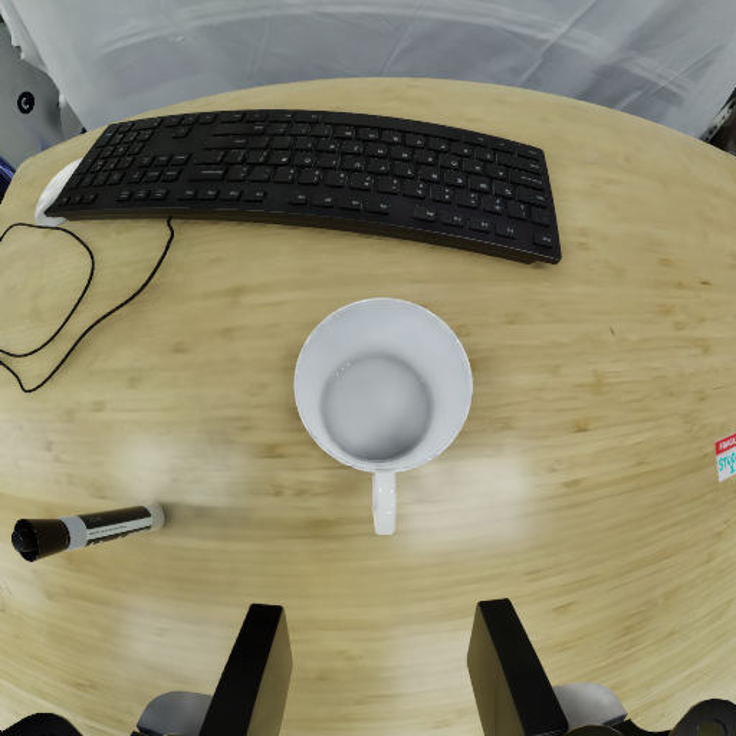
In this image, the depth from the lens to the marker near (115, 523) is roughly 0.158 meters.
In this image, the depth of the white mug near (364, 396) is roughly 0.221 meters.
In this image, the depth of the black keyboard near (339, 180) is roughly 0.247 meters.
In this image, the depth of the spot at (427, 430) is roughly 0.213 meters.
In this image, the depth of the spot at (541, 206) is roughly 0.249 meters.
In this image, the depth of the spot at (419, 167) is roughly 0.257 meters.
